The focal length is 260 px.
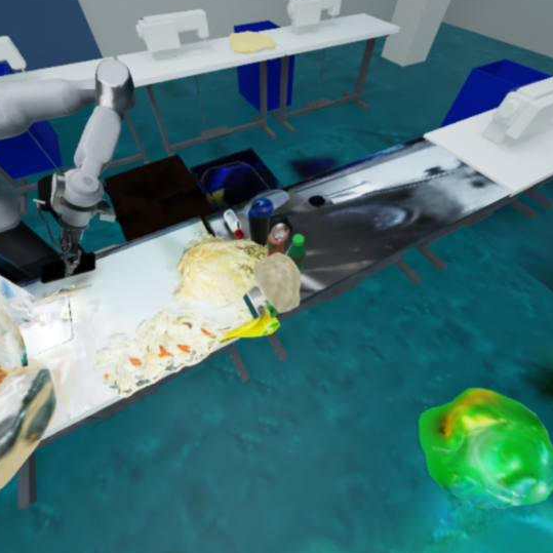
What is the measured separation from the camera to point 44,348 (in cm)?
70.8

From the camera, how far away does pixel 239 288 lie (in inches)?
31.16

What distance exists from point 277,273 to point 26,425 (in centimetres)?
61.3

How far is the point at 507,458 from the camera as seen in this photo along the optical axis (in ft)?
3.534

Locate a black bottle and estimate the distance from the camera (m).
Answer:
[258,214], 0.799 m

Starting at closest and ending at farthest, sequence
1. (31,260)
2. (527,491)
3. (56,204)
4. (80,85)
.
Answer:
(56,204)
(80,85)
(31,260)
(527,491)

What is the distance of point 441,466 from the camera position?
116.5 centimetres

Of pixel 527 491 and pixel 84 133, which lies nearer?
pixel 84 133

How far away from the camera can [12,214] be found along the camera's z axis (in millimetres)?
762

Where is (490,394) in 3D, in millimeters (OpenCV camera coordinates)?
(911, 503, 1202)

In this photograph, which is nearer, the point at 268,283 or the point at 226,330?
the point at 268,283

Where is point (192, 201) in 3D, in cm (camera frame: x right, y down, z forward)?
(-45.0, -38.9, 127.1)

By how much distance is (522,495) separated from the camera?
1031mm

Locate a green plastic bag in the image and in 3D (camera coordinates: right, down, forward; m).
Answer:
(508, 465), at (0.861, 0.707, 1.068)

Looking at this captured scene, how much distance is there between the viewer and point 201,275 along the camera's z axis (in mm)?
762

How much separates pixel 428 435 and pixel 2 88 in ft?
6.203

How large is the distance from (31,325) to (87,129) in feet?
1.942

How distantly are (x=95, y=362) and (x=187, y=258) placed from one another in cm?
38.0

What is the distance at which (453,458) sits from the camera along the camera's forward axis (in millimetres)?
1131
